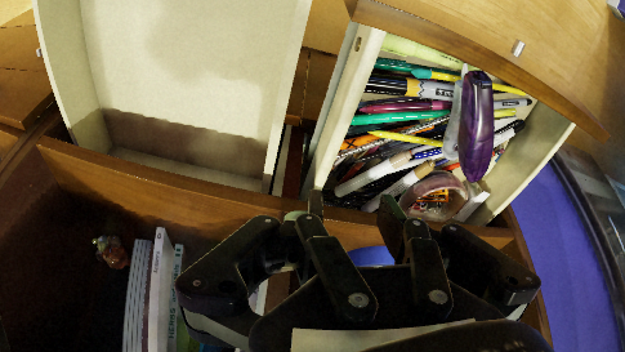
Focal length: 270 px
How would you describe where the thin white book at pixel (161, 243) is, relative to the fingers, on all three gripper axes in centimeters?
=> left: 21.1 cm, down: 11.0 cm, forward: 9.9 cm
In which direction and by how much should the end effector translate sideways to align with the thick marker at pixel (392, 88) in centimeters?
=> right: 5.9 cm
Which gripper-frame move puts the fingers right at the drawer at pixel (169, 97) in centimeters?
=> left: 21.0 cm, up: 6.8 cm, forward: 16.5 cm
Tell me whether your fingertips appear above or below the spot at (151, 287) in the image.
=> above
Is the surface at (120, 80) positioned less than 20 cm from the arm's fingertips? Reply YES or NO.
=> NO
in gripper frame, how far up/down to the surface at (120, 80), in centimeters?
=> up: 9.7 cm
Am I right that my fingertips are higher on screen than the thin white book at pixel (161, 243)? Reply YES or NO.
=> YES
